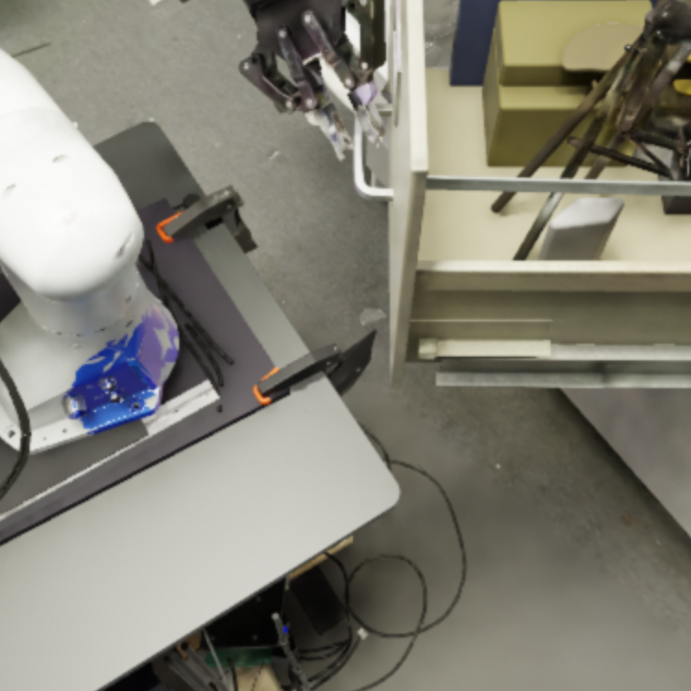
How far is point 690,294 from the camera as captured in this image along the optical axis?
0.66 m

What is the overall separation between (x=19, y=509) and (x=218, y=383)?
247mm

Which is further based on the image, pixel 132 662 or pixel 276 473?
pixel 276 473

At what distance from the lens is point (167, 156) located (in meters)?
1.18

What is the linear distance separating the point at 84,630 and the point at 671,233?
2.238 feet

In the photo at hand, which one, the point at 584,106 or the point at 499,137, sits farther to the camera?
the point at 499,137

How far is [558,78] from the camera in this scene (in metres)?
0.77

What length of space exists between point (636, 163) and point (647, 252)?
96mm

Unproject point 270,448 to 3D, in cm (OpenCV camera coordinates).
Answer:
(-8.2, 11.3, 101.3)

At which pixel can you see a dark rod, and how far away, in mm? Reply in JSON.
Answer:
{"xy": [666, 30], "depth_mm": 634}

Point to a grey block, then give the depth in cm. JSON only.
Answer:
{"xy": [564, 237], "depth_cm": 73.8}

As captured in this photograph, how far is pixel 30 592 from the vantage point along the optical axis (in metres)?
0.94

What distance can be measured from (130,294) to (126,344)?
62 millimetres

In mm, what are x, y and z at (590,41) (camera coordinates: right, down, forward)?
(197, -244, 751)

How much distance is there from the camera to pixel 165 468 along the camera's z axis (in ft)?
3.29

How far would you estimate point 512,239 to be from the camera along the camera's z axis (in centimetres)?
81.5

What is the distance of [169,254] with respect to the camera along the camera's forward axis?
43.51 inches

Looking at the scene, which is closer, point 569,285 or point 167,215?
point 569,285

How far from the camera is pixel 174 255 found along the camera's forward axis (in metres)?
1.10
